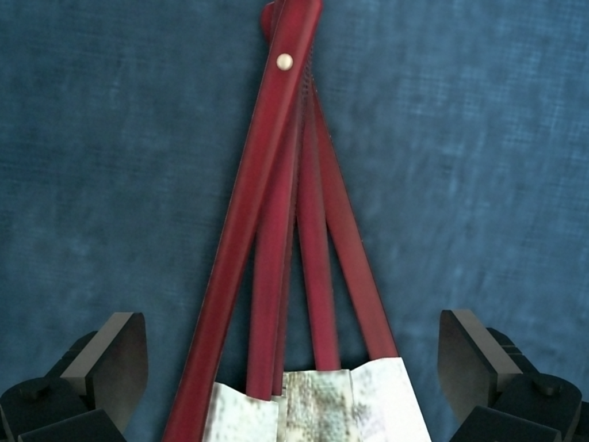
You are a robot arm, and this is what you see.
the folding fan near <295, 152> further from lens than the point at <41, 382>
True or false?
true
Does the camera see the point at <137, 379> at a greater distance than the point at <256, 329>? True or false?
false
What is the true 3D distance from the point at <137, 379> to the folding fan near <295, 152> (m)?
They're about 0.081 m apart.
